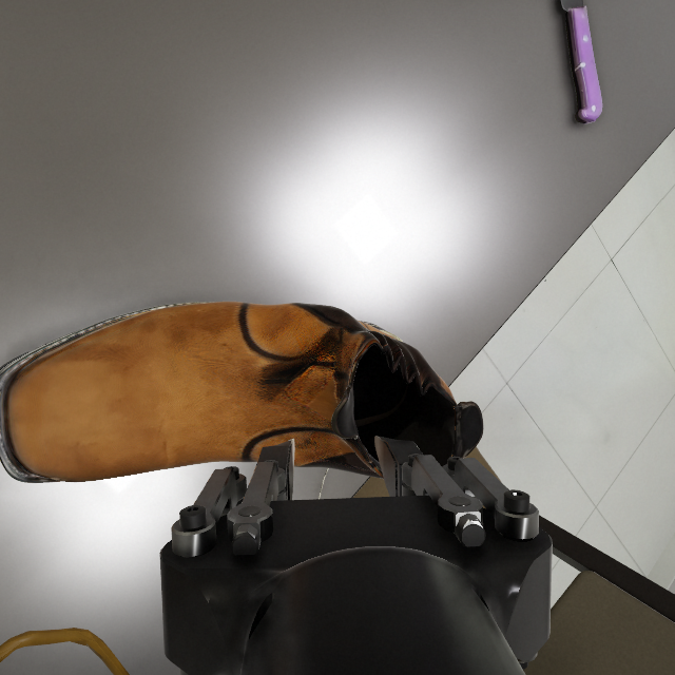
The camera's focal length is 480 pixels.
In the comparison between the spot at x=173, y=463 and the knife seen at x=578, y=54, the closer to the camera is the spot at x=173, y=463.
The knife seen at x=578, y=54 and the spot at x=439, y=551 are 56.8 centimeters apart.
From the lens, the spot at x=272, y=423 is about 29.6 centimeters away.
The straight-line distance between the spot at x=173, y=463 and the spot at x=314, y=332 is 13.1 centimeters.
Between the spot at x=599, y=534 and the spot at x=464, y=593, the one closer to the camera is the spot at x=464, y=593.
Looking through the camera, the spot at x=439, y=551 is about 11.0 centimeters away.
